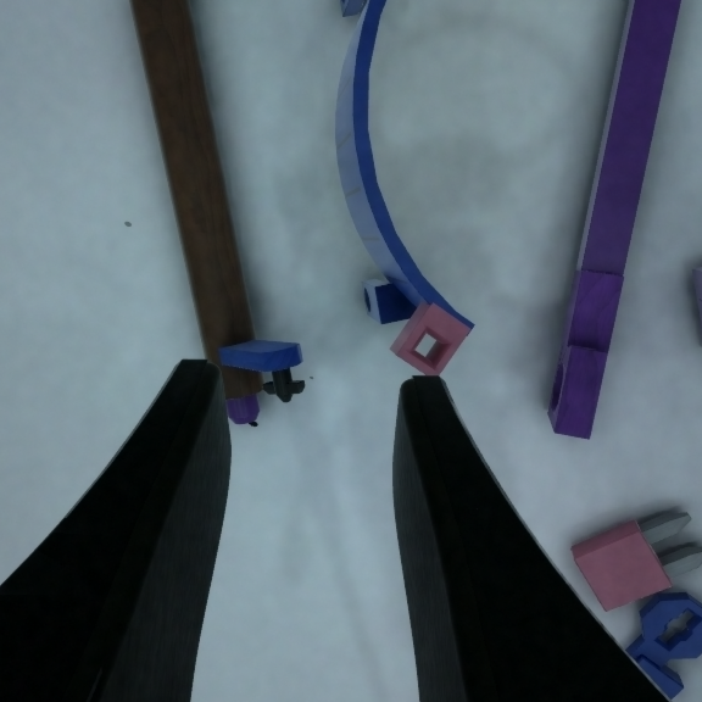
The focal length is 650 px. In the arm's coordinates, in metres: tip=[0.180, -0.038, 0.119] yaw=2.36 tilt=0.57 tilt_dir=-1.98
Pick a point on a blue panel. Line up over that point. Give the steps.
Blue panel: pixel (417, 302)
Spot straight below the gripper: (418, 300)
Gap right in the picture ≈ -0.001 m
Gap up in the picture ≈ -0.003 m
Picture right, in the arm's axes = (cos(yaw), sin(yaw)) = (cos(2.36), sin(2.36)) = (-0.710, 0.704)
Picture up, in the arm's axes = (-sin(yaw), cos(yaw)) = (-0.704, -0.710)
Move = gap right × picture right + gap up × picture up = -0.001 × (-0.710, 0.704) + (-0.003) × (-0.704, -0.710) = (0.003, 0.001) m
Goal = tip + move = (0.180, -0.038) + (0.003, 0.001) = (0.183, -0.037) m
Distance to move = √(0.003² + 0.001²) = 0.003 m
Already lined up (within 0.02 m)? 0.003 < 0.02, so yes
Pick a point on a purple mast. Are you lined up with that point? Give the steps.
Purple mast: pixel (579, 327)
Spot straight below the gripper: (418, 300)
Gap right in the picture ≈ 0.061 m
Gap up in the picture ≈ -0.013 m
Picture right, in the arm's axes = (cos(yaw), sin(yaw)) = (cos(2.36), sin(2.36)) = (-0.710, 0.704)
Picture up, in the arm's axes = (-sin(yaw), cos(yaw)) = (-0.704, -0.710)
Move = gap right × picture right + gap up × picture up = 0.061 × (-0.710, 0.704) + (-0.013) × (-0.704, -0.710) = (-0.034, 0.052) m
Goal = tip + move = (0.180, -0.038) + (-0.034, 0.052) = (0.146, 0.014) m
Distance to move = √((-0.034)² + 0.052²) = 0.062 m
Lined up (within 0.02 m)? 0.062 ≥ 0.02, so no
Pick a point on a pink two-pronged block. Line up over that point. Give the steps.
Pink two-pronged block: pixel (625, 547)
Spot straight below the gripper: (418, 300)
Gap right in the picture ≈ 0.089 m
Gap up in the picture ≈ -0.113 m
Picture right, in the arm's axes = (cos(yaw), sin(yaw)) = (cos(2.36), sin(2.36)) = (-0.710, 0.704)
Picture up, in the arm's axes = (-sin(yaw), cos(yaw)) = (-0.704, -0.710)
Move = gap right × picture right + gap up × picture up = 0.089 × (-0.710, 0.704) + (-0.113) × (-0.704, -0.710) = (0.016, 0.143) m
Goal = tip + move = (0.180, -0.038) + (0.016, 0.143) = (0.196, 0.105) m
Distance to move = √(0.016² + 0.143²) = 0.144 m
Already lined up (within 0.02 m)? 0.144 ≥ 0.02, so no
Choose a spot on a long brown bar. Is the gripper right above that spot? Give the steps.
Long brown bar: pixel (162, 22)
Spot straight below the gripper: (418, 300)
Gap right in the picture ≈ -0.116 m
Gap up in the picture ≈ 0.112 m
Picture right, in the arm's axes = (cos(yaw), sin(yaw)) = (cos(2.36), sin(2.36)) = (-0.710, 0.704)
Picture up, in the arm's axes = (-sin(yaw), cos(yaw)) = (-0.704, -0.710)
Move = gap right × picture right + gap up × picture up = -0.116 × (-0.710, 0.704) + 0.112 × (-0.704, -0.710) = (0.004, -0.161) m
Goal = tip + move = (0.180, -0.038) + (0.004, -0.161) = (0.184, -0.199) m
Distance to move = √(0.004² + (-0.161)²) = 0.161 m
Lined up (within 0.02 m)? 0.161 ≥ 0.02, so no
